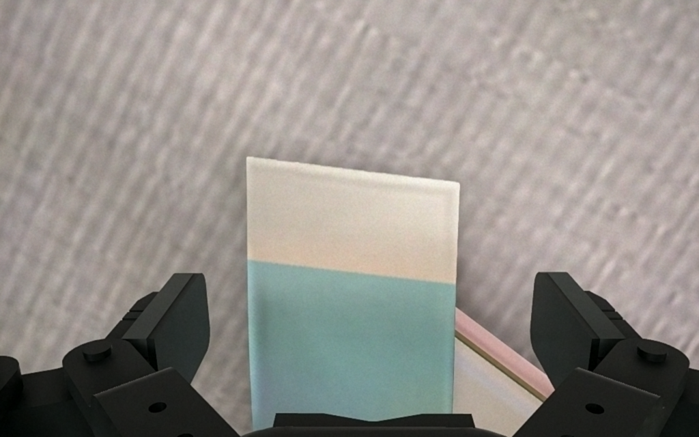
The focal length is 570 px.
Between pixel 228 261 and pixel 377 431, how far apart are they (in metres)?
0.161

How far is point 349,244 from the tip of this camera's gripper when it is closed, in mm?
34

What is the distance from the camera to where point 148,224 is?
0.767 ft

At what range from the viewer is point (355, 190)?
0.184 metres

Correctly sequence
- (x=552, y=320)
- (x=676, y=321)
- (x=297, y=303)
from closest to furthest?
(x=552, y=320) → (x=297, y=303) → (x=676, y=321)

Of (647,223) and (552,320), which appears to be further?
(647,223)

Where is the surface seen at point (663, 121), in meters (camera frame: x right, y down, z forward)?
(0.121, -0.037, 0.221)

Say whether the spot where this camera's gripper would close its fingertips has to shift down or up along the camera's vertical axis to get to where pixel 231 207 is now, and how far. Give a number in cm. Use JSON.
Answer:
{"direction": "up", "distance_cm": 2.6}

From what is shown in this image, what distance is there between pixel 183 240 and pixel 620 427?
191 millimetres

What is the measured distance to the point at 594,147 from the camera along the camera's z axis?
0.223 metres

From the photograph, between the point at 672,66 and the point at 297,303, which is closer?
the point at 297,303

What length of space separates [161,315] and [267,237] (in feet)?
0.224

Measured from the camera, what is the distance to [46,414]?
0.100 metres

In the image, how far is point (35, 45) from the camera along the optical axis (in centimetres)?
22.1

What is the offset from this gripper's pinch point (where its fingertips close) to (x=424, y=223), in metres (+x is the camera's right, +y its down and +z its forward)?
(0.019, -0.020, 0.029)

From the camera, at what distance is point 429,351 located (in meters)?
0.193

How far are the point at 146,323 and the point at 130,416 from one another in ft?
0.135

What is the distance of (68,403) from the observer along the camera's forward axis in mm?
100

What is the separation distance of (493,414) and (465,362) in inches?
0.87

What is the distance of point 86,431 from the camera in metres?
0.103

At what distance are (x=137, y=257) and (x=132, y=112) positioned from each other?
0.194 feet

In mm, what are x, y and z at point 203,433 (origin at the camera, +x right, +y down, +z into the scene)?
(-19, 28, 76)

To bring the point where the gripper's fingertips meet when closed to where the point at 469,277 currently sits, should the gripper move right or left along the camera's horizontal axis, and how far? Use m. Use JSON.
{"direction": "right", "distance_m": 0.044}

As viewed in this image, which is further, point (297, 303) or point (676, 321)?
point (676, 321)

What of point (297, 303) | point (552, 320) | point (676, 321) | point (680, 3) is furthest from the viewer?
point (676, 321)

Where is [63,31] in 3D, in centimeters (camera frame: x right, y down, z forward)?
(-11.0, -7.2, 22.0)

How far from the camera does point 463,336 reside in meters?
0.198
